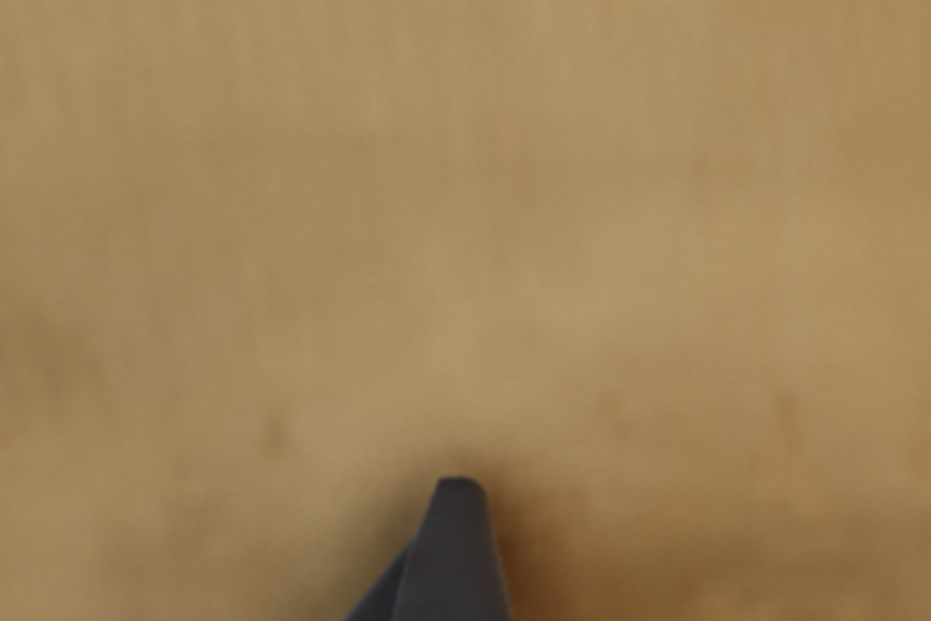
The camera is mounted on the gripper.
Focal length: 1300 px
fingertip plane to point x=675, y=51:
1.6 cm
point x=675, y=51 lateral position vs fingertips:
right by 1.8 cm
